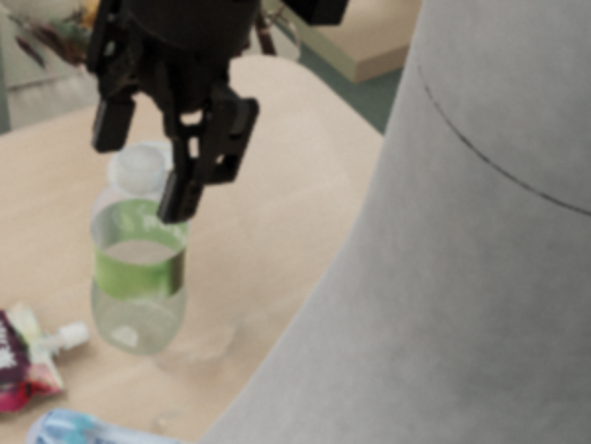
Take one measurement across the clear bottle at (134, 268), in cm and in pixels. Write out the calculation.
Physical span ≈ 6.2 cm
Endpoints: (92, 268), (186, 268)
Apparent span = 186 - 92 = 94 px
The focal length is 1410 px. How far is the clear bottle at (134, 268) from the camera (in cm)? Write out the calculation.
Depth = focal length · physical span / apparent span = 1410 · 6.2 / 94 = 93.0 cm
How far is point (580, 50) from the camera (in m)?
0.318
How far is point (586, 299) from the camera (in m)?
0.371
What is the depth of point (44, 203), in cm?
109.0
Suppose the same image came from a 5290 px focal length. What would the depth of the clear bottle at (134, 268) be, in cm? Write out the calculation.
Depth = focal length · physical span / apparent span = 5290 · 6.2 / 94 = 348.9 cm
